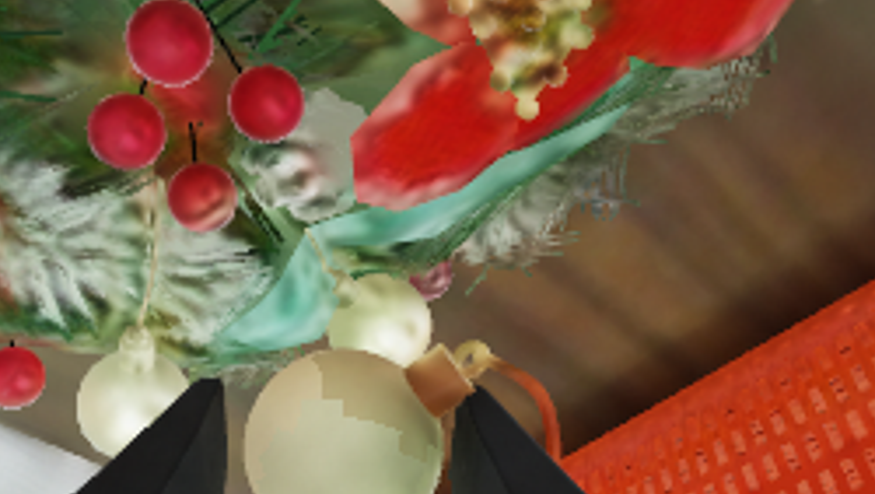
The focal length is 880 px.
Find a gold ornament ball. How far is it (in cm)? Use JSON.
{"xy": [334, 429], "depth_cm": 9.7}
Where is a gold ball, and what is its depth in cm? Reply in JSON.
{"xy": [117, 411], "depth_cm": 17.9}
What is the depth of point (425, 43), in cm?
16.6
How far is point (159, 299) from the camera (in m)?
0.18
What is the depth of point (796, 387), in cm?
29.2
